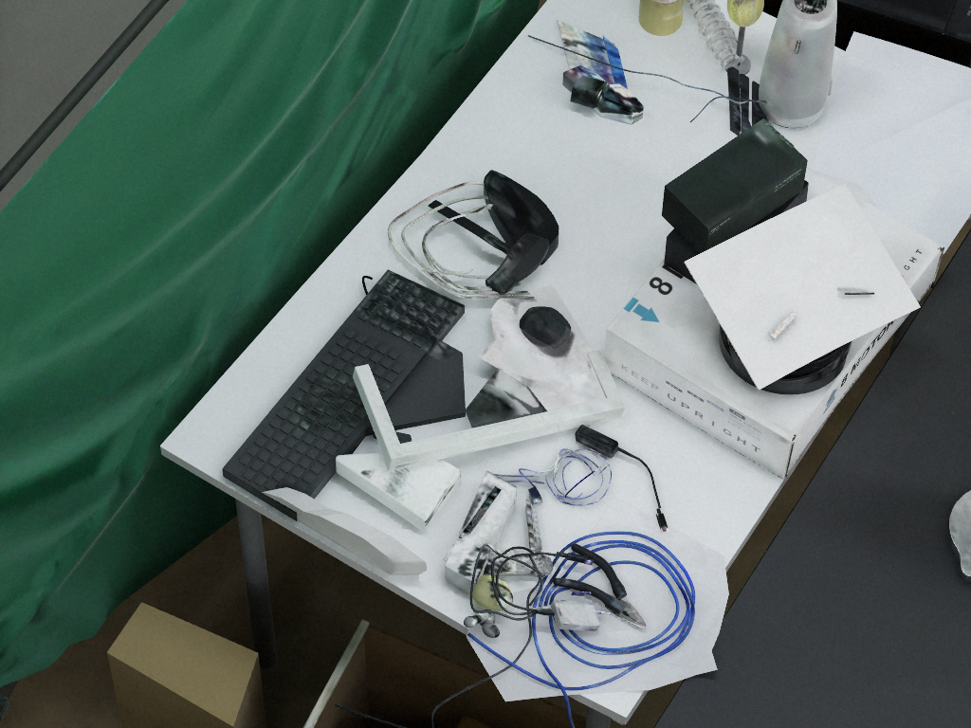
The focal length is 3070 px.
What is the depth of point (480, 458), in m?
4.553
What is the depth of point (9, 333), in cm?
393.3
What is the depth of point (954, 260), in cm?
471.2
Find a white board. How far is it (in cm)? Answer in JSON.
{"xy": [826, 246], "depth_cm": 450.6}
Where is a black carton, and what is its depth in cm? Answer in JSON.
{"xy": [708, 191], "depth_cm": 448.4}
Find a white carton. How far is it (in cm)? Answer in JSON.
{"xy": [662, 340], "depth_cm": 452.9}
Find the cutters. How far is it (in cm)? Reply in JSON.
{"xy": [618, 591], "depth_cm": 441.9}
